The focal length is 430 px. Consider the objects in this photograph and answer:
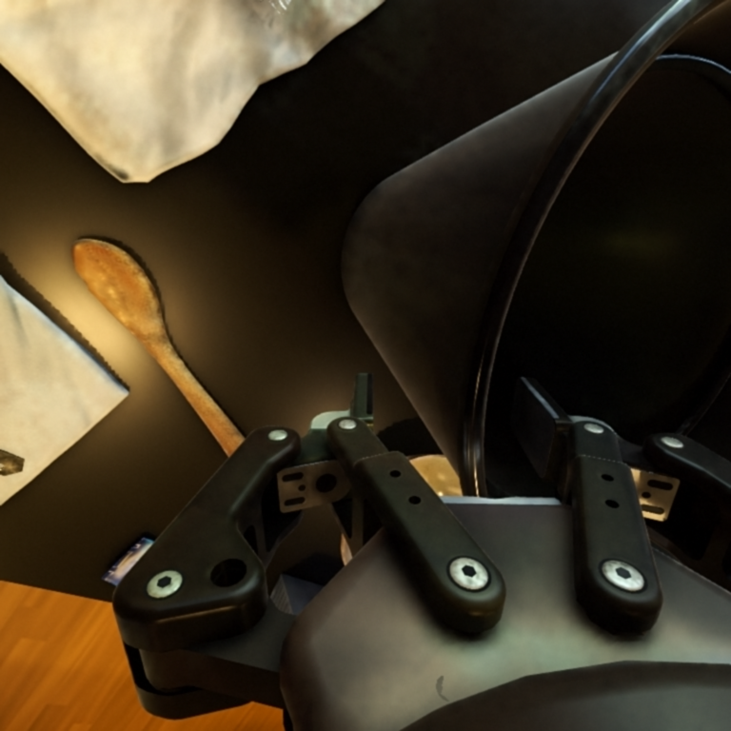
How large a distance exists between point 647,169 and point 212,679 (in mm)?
346

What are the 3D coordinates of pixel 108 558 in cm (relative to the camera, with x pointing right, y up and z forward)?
(-23.6, -17.6, 39.7)

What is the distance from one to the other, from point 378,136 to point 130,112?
0.602ft

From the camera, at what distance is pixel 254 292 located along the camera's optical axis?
0.37 metres

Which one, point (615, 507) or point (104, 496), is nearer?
point (615, 507)

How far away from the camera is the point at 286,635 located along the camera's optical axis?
7.0 cm

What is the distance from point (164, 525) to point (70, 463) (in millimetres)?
102

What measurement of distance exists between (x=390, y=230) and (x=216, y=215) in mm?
158

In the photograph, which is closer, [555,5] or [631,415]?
[631,415]

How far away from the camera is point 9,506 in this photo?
1.144 ft

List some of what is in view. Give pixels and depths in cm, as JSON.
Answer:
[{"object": "wooden spoon", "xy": [128, 293], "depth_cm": 32.2}]

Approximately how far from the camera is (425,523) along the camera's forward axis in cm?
7.9

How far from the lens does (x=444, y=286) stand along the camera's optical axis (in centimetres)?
17.0

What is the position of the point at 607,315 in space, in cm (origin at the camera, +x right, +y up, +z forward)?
(19.7, 4.1, 35.2)

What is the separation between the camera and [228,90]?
30.0cm

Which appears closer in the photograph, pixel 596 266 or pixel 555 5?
pixel 596 266

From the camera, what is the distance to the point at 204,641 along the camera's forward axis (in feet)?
0.23

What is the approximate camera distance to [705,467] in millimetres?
105
